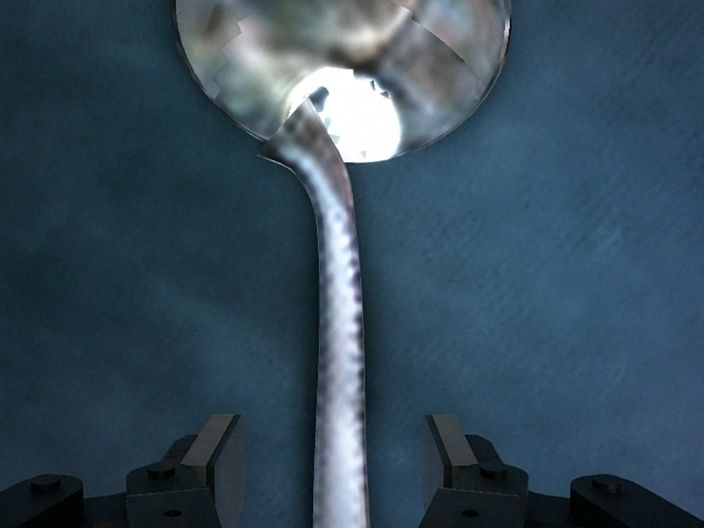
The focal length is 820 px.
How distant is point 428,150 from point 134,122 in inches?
2.96

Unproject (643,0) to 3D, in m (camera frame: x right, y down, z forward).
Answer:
(0.073, -0.066, 0.206)

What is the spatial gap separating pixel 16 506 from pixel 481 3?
13.5 centimetres

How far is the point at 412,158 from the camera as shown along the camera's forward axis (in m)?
0.210

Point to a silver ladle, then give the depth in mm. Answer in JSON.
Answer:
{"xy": [376, 76], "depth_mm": 207}

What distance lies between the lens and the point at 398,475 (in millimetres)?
219

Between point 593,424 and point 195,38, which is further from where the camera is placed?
point 593,424

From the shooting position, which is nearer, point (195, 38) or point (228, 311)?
point (195, 38)

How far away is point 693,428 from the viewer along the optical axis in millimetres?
217

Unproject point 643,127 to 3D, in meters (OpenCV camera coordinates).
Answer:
(0.074, -0.035, 0.209)

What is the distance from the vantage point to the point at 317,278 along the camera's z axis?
0.213 meters

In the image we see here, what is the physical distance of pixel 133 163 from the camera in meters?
0.211

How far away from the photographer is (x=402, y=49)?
0.202m

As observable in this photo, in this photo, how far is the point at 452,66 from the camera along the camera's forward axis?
7.77 inches

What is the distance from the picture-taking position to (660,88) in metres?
0.208

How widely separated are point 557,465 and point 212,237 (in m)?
0.109

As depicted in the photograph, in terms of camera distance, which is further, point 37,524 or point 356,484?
point 356,484
